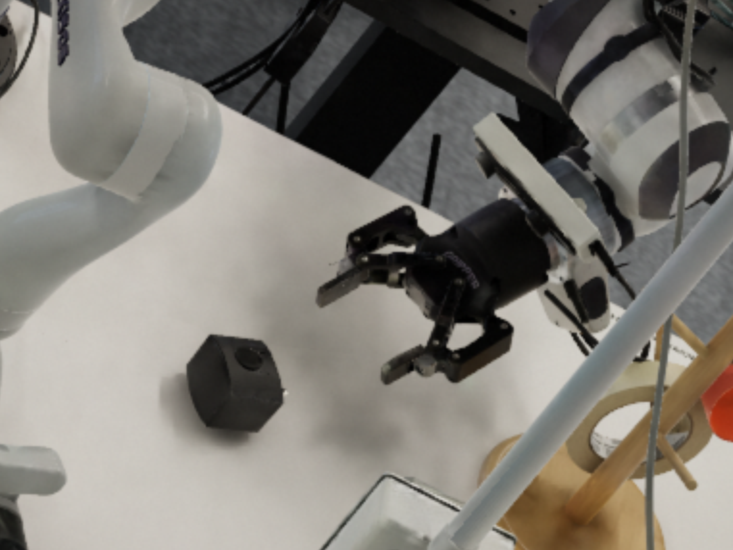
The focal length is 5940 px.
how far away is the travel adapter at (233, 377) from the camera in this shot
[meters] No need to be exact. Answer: 4.4 meters
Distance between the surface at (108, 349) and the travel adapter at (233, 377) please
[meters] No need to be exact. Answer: 0.1 meters
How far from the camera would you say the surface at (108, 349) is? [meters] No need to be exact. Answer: 4.5 meters
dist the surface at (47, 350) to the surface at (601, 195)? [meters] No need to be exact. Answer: 0.5 meters
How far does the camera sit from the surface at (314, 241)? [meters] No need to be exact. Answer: 4.7 meters
